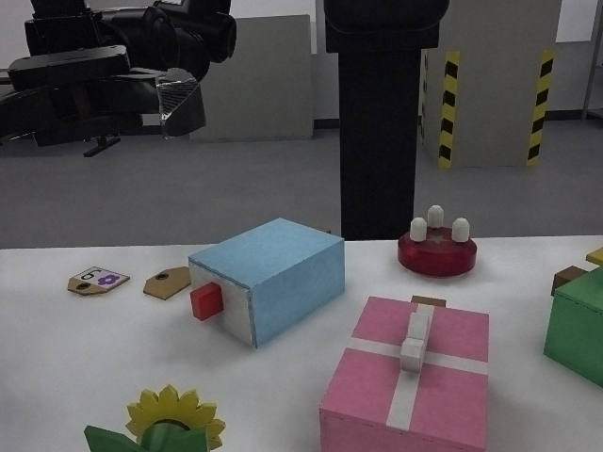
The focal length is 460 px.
The 3D distance between the purple flower tag at (92, 282) and the blue box at (270, 256) comes to 0.199 m.
Checking the sunflower at (182, 422) against the purple flower tag at (92, 282), the farther from the camera turns out to be the purple flower tag.
From where the picture was taken, pixel (57, 390) is about 0.317 m away.
As the crow flies, pixel (601, 431) to pixel (602, 310) is 0.069 m.
The distance from the camera to the blue box at (270, 256) is 0.367 m.
The camera is separated from the brown tag at (181, 276) by 0.451 m.
Of the two, the pink box at (407, 393) and pixel (602, 310), the farther is pixel (602, 310).
